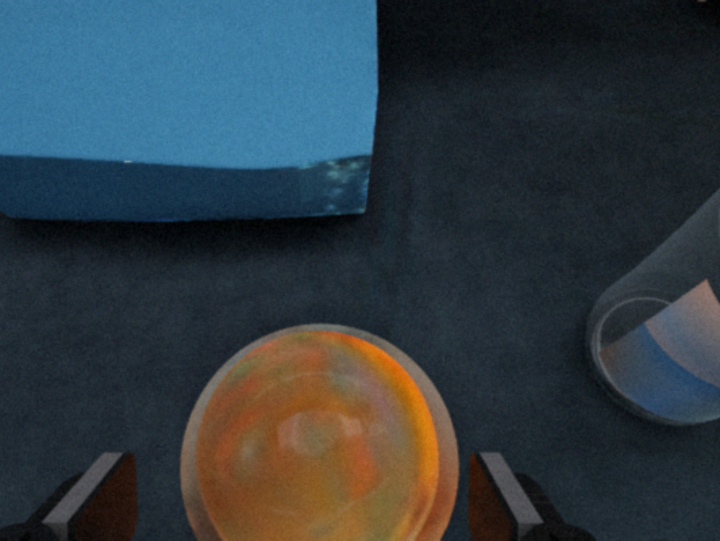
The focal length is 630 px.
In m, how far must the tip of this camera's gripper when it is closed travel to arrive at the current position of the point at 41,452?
0.097

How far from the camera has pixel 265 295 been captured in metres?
0.227

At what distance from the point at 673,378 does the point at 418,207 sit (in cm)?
10.6

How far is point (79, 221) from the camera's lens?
0.236m

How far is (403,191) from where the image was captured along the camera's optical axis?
244mm

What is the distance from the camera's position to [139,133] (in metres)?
0.191

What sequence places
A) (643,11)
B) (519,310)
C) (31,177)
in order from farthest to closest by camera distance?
(643,11) → (519,310) → (31,177)

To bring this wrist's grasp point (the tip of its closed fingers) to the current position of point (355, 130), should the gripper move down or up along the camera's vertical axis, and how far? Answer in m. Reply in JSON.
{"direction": "up", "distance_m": 0.098}

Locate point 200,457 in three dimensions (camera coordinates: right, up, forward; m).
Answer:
(-0.043, -0.050, 0.169)

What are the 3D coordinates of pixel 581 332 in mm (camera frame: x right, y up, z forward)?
(78, -22, 226)

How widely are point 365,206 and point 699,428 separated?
0.445 ft

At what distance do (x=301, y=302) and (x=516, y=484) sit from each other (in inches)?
4.24

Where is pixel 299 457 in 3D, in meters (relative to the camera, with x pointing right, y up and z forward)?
(-0.015, -0.046, 0.155)

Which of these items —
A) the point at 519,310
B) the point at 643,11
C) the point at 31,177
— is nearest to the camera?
the point at 31,177

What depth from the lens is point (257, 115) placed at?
0.637 ft

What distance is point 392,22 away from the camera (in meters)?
0.275

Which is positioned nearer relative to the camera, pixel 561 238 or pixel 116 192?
pixel 116 192

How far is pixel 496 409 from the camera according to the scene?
215 mm

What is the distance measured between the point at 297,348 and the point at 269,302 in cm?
5.6

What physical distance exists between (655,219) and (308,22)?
0.147 m

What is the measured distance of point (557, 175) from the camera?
0.249m

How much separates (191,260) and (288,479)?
10.5 centimetres

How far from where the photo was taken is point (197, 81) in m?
0.198

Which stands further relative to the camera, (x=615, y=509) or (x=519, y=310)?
(x=519, y=310)

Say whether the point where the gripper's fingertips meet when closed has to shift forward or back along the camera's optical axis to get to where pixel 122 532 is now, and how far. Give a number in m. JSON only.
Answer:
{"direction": "back", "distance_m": 0.018}

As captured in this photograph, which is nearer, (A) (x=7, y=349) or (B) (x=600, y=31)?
(A) (x=7, y=349)

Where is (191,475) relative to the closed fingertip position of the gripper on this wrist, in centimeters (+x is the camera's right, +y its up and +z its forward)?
(-4.0, -1.1, 3.5)
